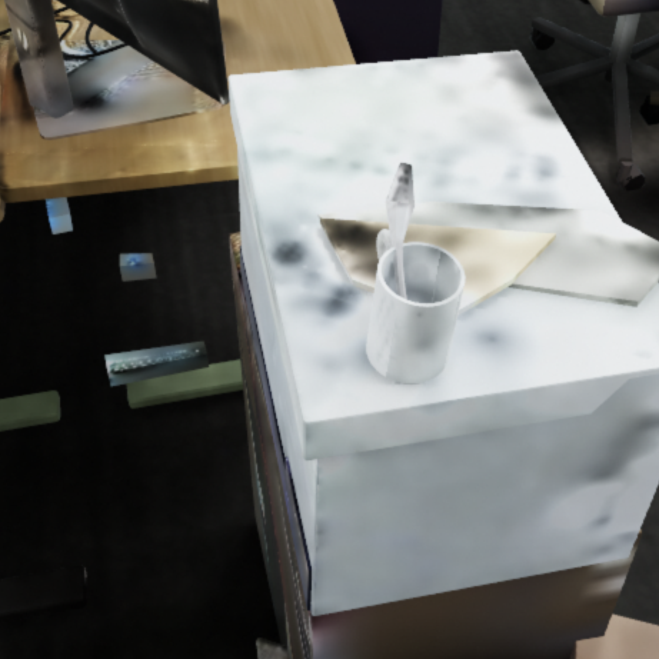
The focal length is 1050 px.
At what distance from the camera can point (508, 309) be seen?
0.895m

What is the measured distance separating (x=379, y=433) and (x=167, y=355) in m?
0.747

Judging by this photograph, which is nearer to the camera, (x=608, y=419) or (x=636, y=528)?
(x=608, y=419)

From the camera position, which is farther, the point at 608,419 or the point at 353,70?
the point at 353,70

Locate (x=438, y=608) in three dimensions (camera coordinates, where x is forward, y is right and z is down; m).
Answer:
(1.144, 0.117, 0.297)

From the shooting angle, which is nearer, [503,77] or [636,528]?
[636,528]

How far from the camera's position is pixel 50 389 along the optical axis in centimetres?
210.7

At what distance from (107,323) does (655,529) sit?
115.9 centimetres

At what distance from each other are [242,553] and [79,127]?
2.655ft

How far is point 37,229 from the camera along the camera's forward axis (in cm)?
242.1

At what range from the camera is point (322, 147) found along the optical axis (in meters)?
1.047

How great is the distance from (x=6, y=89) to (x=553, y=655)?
1061 millimetres

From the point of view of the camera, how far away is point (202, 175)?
1393 mm

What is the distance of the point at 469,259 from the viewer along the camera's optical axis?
920 millimetres

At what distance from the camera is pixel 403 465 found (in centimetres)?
87.8

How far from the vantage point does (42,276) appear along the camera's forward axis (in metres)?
2.319

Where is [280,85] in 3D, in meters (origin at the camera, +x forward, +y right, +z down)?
(1.123, -0.052, -0.264)
